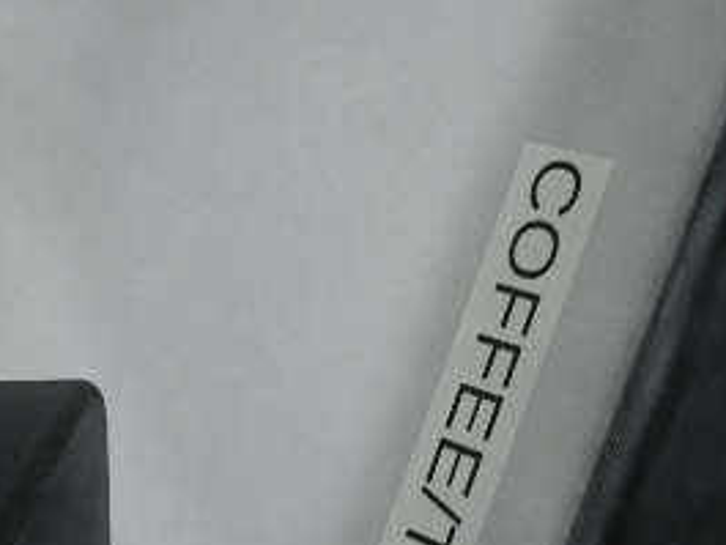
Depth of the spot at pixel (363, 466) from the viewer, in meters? 0.233 m
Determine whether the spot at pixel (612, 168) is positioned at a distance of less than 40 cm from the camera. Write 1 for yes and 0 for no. 1
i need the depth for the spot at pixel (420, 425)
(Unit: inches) 9.0 in
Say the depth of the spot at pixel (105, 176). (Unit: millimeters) 288 mm
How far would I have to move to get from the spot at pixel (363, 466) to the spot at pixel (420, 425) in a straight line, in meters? 0.010 m
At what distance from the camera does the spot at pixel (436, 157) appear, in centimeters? 23.7 cm
